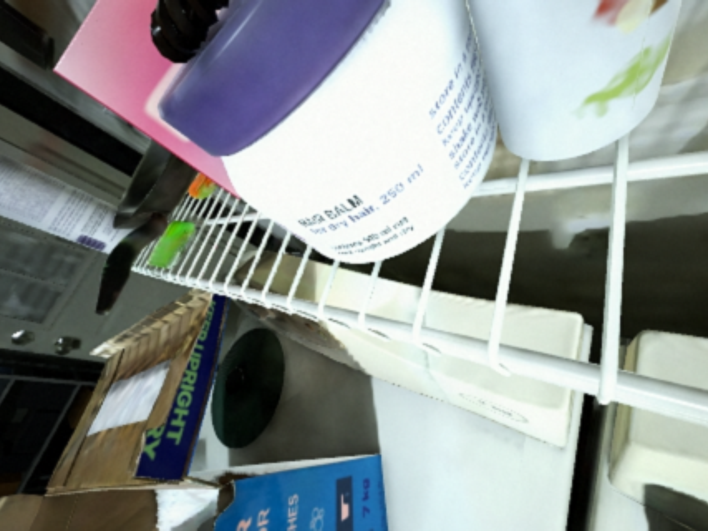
<question>Is the white jar at (363, 145) at less than 40mm from the camera?
(1) No (2) Yes</question>
<answer>(1)</answer>
<question>distance from camera to pixel (354, 171)?
(1) 19mm (2) 38mm (3) 76mm (4) 153mm</question>
<answer>(3)</answer>
<question>Depth reading at the black frying pan at (146, 186)?
(1) 463mm (2) 1016mm (3) 2232mm (4) 211mm</question>
<answer>(1)</answer>
<question>Estimate the distance between the camera and the dark green disc at (247, 414).
(1) 284mm (2) 550mm</question>
<answer>(2)</answer>
<question>Hey, which is nearer the camera, pixel (111, 5) or pixel (436, 470)?
(1) pixel (111, 5) (2) pixel (436, 470)</question>
<answer>(1)</answer>
<question>Quick one: how much further out is pixel (544, 218) than pixel (486, 384)?
(1) 225mm (2) 377mm (3) 634mm</question>
<answer>(1)</answer>
<question>Is pixel (481, 503) located more distant from the camera compared to pixel (664, 289)?
(1) No (2) Yes</question>
<answer>(1)</answer>
